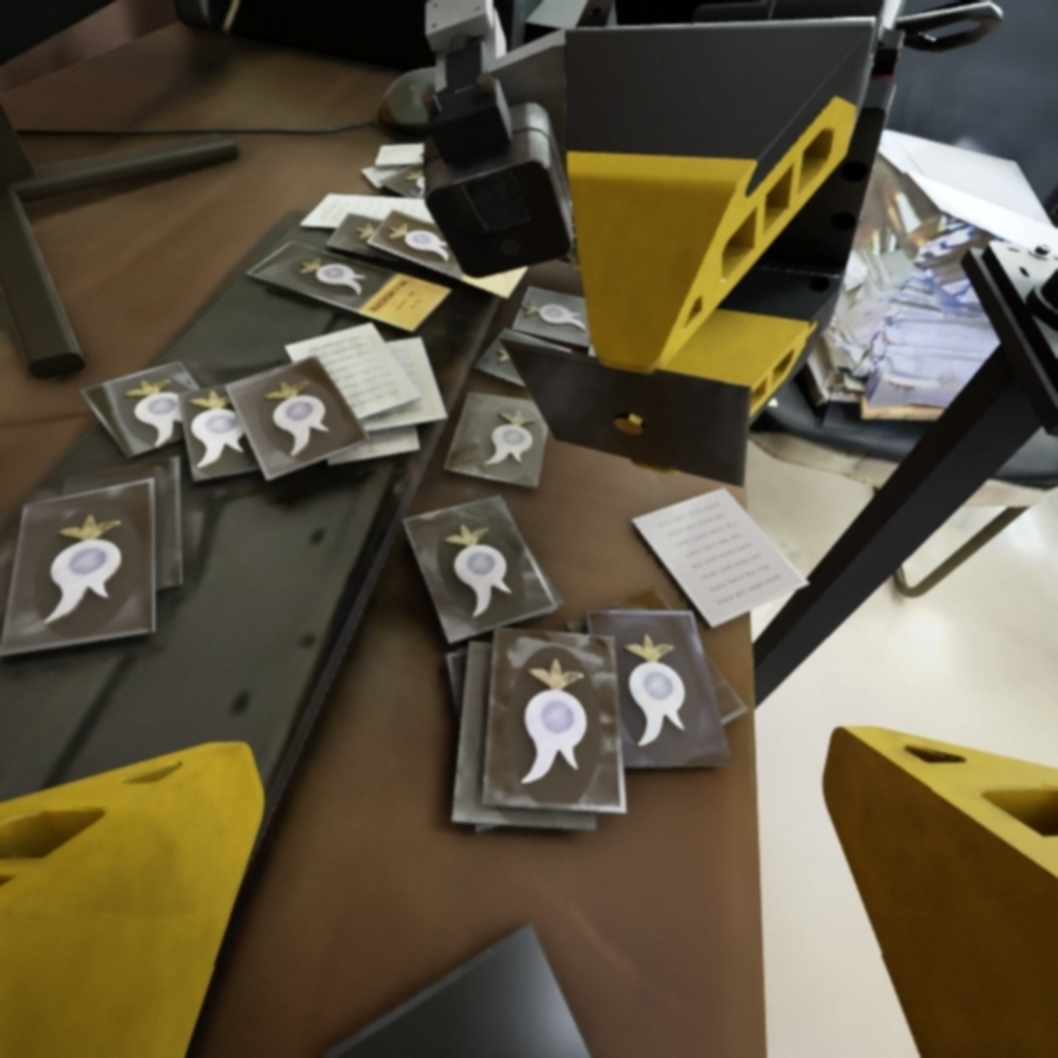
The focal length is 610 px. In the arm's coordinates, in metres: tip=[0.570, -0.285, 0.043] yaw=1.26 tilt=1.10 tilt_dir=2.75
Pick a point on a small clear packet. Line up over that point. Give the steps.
Small clear packet: at (459, 564)
Spot straight below the gripper: (491, 883)
Offset right in the image: about -0.016 m
Offset up in the image: about 0.102 m
Image right, in the arm's axes = (cos(yaw), sin(yaw)) = (cos(1.26), sin(1.26)) = (0.306, 0.952)
Image up, in the arm's axes = (-sin(yaw), cos(yaw)) = (-0.952, 0.306)
Move = offset right * image right + offset up * image up = -0.016 * (0.306, 0.952) + 0.102 * (-0.952, 0.306) = (-0.102, 0.016) m
Target = tip + move = (0.570, -0.285) + (-0.102, 0.016) = (0.468, -0.269) m
Distance to move = sqrt((-0.102)^2 + 0.016^2) = 0.103 m
Lined up before the move (within 0.02 m)? 0.103 >= 0.02, so no
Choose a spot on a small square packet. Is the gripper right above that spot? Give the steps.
Small square packet: at (283, 436)
Spot straight below the gripper: (491, 883)
Offset right in the image: about -0.086 m
Offset up in the image: about 0.143 m
Image right, in the arm's axes = (cos(yaw), sin(yaw)) = (cos(1.26), sin(1.26)) = (0.306, 0.952)
Image up, in the arm's axes = (-sin(yaw), cos(yaw)) = (-0.952, 0.306)
Move = offset right * image right + offset up * image up = -0.086 * (0.306, 0.952) + 0.143 * (-0.952, 0.306) = (-0.162, -0.038) m
Target = tip + move = (0.570, -0.285) + (-0.162, -0.038) = (0.408, -0.323) m
Distance to move = sqrt((-0.162)^2 + (-0.038)^2) = 0.166 m
Lined up (within 0.02 m)? 0.166 >= 0.02, so no
